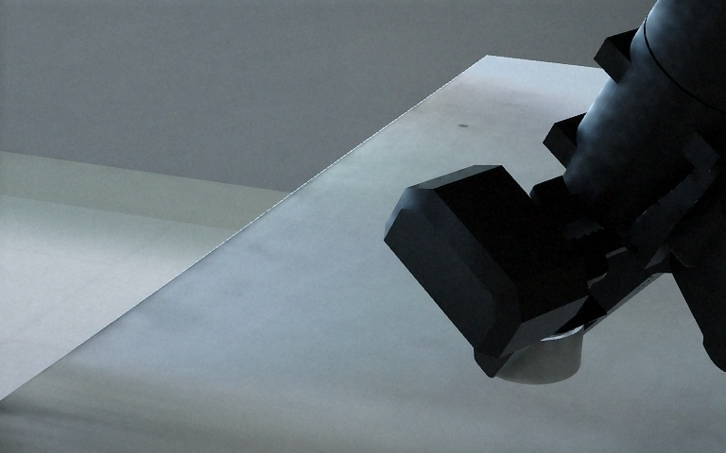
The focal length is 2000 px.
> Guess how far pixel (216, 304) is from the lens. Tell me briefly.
Pixel (216, 304) sits about 93.3 cm away.
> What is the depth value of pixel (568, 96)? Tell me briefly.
Pixel (568, 96) sits about 125.3 cm away.
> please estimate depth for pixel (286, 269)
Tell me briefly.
Pixel (286, 269) sits about 97.5 cm away.
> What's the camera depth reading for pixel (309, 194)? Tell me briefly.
107.8 cm from the camera.
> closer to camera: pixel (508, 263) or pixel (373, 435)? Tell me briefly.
Pixel (508, 263) sits closer.
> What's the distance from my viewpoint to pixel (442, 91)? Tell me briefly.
126.3 cm.
